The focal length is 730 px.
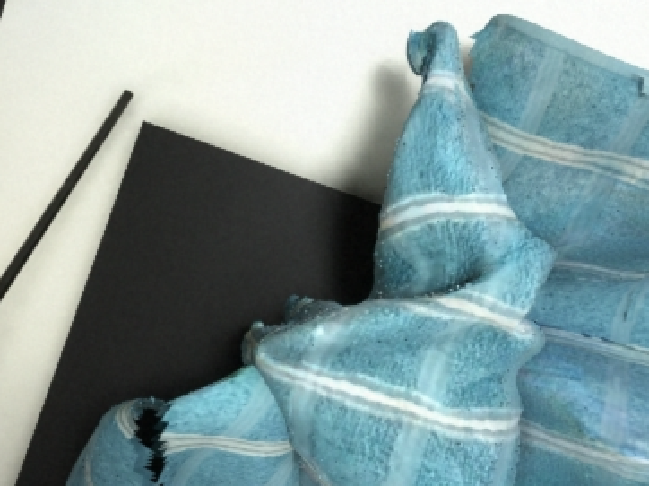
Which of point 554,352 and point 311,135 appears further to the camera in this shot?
point 311,135

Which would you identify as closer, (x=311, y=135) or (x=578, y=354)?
(x=578, y=354)

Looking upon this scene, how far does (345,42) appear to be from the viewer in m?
0.393

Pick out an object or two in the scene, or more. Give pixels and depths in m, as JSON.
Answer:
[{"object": "blue cloth", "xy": [477, 355], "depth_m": 0.303}]

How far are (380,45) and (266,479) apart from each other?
23.0cm

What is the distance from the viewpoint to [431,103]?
0.301 meters

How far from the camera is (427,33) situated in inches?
12.99

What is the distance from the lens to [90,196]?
1.331 feet

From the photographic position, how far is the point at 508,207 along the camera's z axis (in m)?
0.312

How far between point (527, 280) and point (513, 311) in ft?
0.047

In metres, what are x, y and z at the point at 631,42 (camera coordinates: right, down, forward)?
(0.168, -0.110, 0.379)

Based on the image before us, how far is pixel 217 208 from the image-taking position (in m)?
0.390

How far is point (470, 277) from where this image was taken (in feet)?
0.944

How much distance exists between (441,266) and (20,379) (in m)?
0.247

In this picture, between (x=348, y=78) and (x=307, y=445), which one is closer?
(x=307, y=445)

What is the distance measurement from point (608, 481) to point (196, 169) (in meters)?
0.254

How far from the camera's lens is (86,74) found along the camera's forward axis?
40.5 cm

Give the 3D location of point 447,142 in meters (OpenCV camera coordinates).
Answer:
(0.051, -0.041, 0.295)
